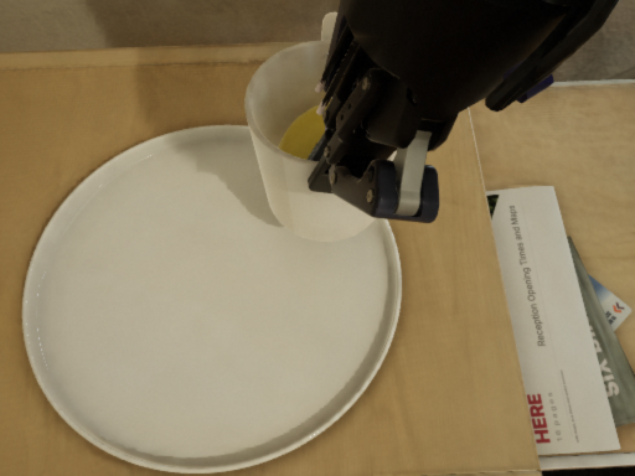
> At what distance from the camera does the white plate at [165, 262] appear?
0.456 meters
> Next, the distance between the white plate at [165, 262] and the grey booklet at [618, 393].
0.348 meters
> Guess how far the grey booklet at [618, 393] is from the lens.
0.445 meters
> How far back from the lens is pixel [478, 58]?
0.192 meters
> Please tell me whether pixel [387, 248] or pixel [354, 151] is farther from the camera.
Pixel [387, 248]
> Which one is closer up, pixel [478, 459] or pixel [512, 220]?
Pixel [478, 459]
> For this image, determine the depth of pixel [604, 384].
0.448 meters
